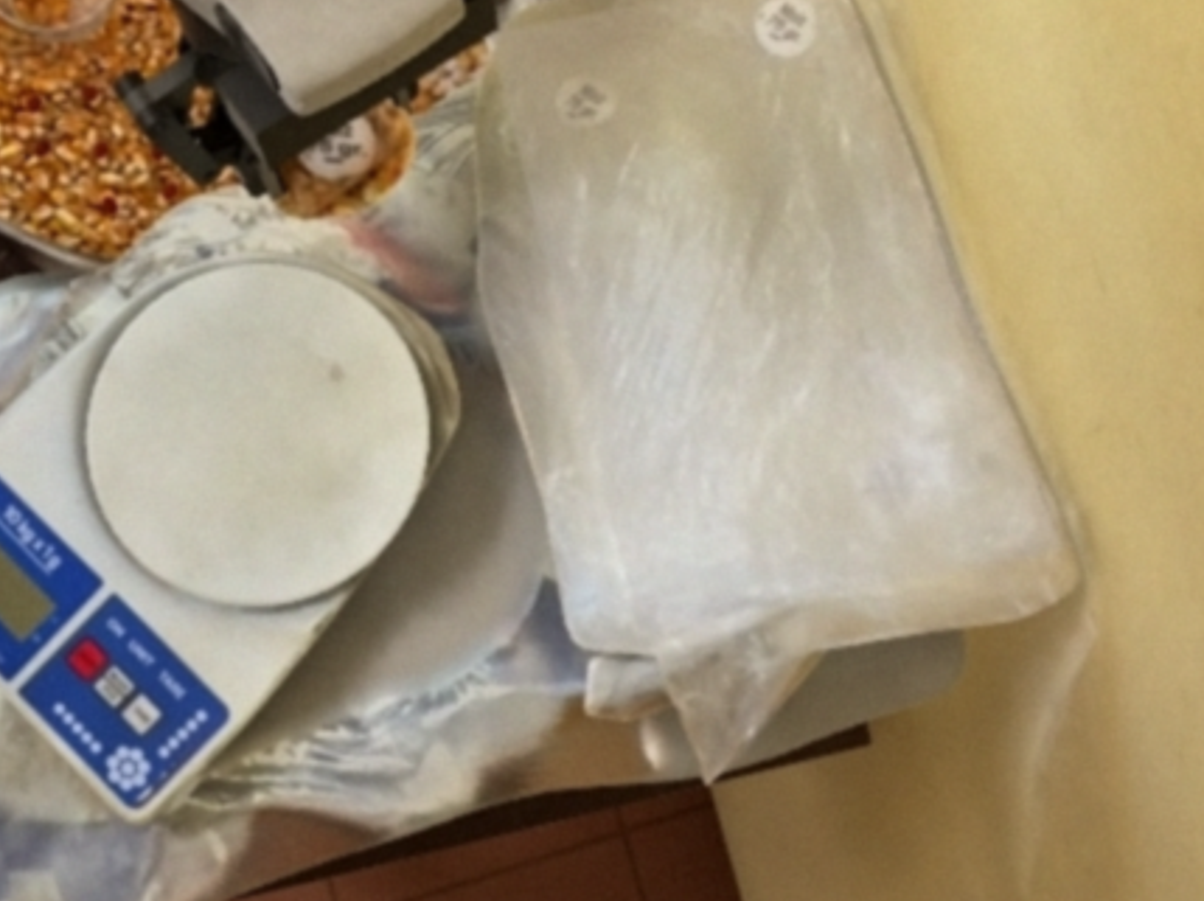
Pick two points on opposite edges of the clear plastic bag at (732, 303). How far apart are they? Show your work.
Physical size ≈ 16.9 cm
Opposite edges: (567, 345), (948, 249)
Apparent size = √((948 - 567)² + (345 - 249)²) = 393 px
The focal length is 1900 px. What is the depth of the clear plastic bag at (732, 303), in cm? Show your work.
Distance = focal length · physical size / apparent size = 1900 · 16.9 / 393 = 81.7 cm
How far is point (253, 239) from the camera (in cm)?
87.9
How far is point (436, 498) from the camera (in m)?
0.842
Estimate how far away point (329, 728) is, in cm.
82.1
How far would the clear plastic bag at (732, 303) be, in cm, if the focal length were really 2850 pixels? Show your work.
Distance = focal length · physical size / apparent size = 2850 · 16.9 / 393 = 122.6 cm
